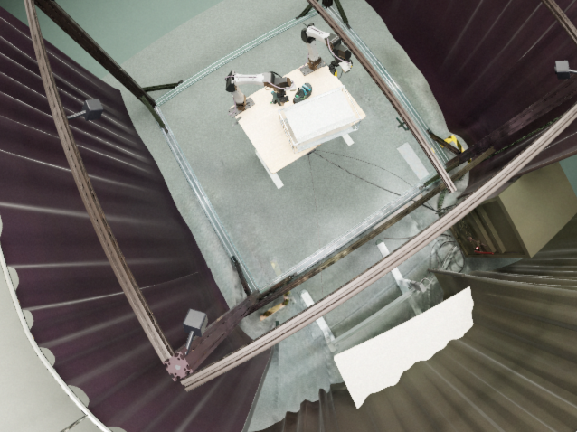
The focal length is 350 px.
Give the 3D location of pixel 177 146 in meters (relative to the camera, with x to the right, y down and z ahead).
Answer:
(-1.018, -0.640, 3.074)

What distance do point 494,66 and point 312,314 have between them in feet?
7.355

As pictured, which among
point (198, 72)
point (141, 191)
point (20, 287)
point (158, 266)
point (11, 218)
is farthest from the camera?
point (198, 72)

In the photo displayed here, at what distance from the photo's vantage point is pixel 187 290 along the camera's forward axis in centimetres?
237.3

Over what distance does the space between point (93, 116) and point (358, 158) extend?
2.265m

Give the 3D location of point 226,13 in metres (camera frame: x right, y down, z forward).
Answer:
(-0.628, -2.146, 3.229)

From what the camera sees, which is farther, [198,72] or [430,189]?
[198,72]

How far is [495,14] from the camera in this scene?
71.52 inches

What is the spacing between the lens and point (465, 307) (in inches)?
86.28

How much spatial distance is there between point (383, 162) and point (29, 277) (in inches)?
107.99

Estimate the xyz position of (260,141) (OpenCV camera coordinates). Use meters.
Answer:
(-0.191, -0.522, 2.405)

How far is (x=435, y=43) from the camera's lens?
2662 millimetres

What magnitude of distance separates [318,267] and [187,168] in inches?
62.04

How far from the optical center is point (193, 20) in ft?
10.637

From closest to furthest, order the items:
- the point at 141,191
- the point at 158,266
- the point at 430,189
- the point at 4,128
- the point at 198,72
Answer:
the point at 4,128 → the point at 158,266 → the point at 141,191 → the point at 430,189 → the point at 198,72

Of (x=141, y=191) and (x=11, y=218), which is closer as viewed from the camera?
(x=11, y=218)

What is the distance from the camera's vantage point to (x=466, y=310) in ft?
7.182

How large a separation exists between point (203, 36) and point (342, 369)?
330.5 cm

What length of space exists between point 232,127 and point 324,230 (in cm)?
123.6

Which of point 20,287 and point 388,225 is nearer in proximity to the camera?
point 20,287

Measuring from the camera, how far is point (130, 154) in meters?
2.639

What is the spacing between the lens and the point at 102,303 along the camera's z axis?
138.5 cm

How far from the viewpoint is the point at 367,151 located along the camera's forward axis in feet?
9.855
